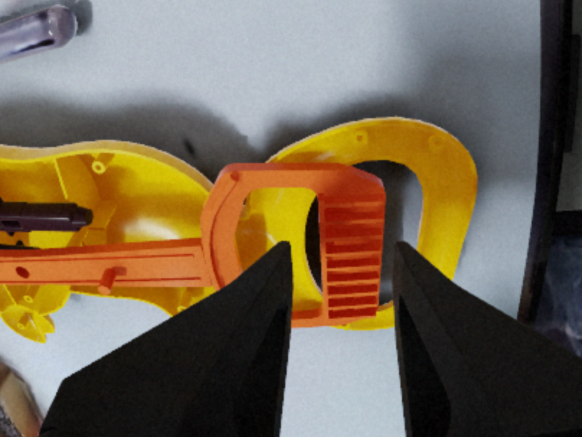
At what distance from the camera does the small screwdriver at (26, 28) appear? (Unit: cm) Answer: 11.8
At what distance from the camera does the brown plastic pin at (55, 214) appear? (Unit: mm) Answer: 136
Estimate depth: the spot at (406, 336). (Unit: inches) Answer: 4.0
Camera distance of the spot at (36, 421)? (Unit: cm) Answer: 30.9
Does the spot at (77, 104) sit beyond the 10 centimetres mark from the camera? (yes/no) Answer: Yes.
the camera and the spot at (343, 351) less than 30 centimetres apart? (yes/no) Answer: Yes.
